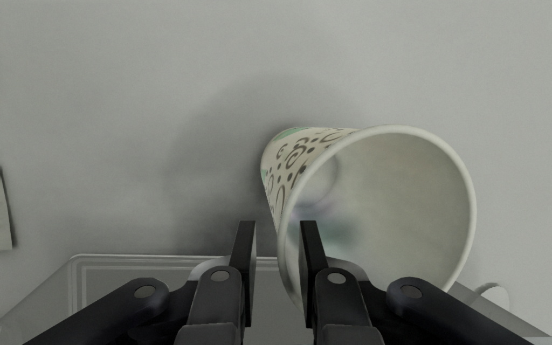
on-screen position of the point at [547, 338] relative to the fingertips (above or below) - below
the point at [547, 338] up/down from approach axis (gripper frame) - down 63 millimetres
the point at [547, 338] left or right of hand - right
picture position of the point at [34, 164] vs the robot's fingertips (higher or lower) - higher
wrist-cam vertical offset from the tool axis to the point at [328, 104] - up 53 millimetres
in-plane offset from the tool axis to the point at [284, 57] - right 5 millimetres and up 84 millimetres
